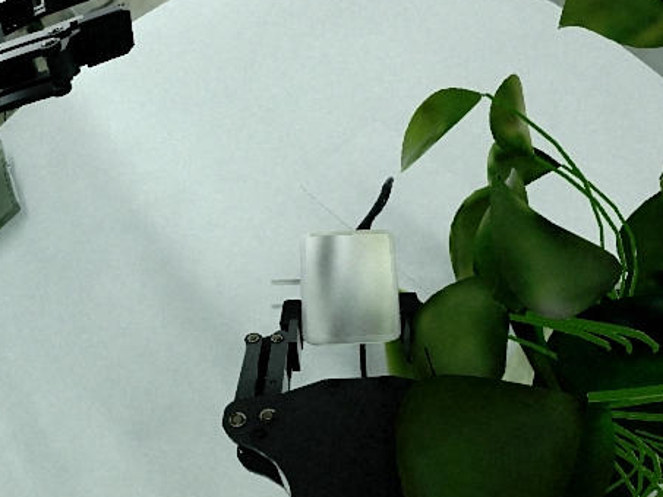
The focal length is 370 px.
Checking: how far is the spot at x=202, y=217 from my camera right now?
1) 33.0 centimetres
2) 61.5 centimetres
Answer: 1
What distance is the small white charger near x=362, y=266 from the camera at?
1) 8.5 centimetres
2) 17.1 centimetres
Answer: 2
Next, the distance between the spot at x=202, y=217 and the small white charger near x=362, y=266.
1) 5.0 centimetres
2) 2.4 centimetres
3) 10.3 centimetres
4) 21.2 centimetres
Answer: 4
